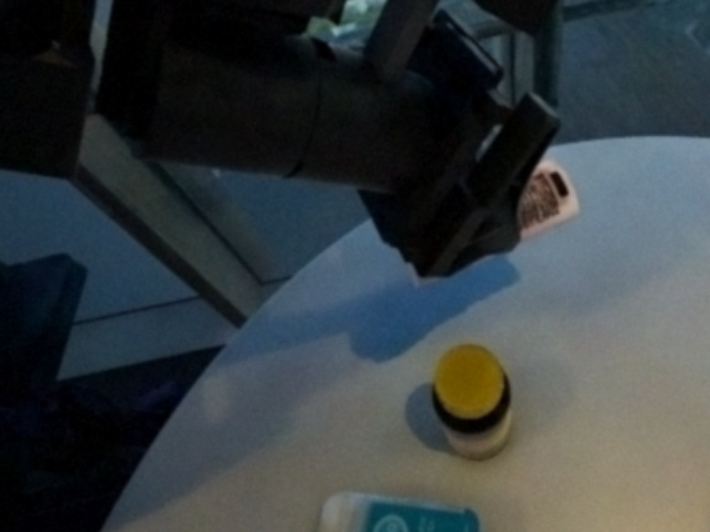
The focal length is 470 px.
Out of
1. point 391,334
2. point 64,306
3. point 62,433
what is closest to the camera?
point 391,334

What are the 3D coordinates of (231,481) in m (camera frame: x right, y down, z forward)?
(-0.080, 0.155, 0.396)

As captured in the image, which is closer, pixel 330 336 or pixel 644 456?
pixel 644 456

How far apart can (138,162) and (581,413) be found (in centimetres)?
124.7

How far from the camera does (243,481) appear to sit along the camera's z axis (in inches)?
15.48

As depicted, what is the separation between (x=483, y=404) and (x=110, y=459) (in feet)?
1.44

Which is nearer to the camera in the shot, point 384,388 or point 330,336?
point 384,388

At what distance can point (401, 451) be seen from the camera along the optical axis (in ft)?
1.20

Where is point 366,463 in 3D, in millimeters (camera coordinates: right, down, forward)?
(16, 143, 371)

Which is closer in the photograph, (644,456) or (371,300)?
(644,456)

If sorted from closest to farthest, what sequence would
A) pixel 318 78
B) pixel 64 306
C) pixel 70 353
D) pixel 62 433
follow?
pixel 318 78, pixel 62 433, pixel 64 306, pixel 70 353

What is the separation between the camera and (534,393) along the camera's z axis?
35.7cm

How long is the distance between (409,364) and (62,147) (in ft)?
1.01

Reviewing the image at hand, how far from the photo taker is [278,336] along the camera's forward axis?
0.45m

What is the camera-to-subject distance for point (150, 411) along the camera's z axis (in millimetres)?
540

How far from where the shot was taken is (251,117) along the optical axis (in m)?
0.16

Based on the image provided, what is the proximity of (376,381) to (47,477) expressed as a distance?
168.1 centimetres

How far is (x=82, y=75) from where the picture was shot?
0.13 m

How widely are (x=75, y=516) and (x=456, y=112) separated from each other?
1499 mm

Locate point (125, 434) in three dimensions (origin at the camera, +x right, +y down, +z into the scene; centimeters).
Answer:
(-20.7, 15.8, 54.2)

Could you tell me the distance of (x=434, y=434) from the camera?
0.36 metres

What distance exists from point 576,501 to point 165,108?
33.4 cm

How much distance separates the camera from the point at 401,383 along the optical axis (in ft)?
1.29
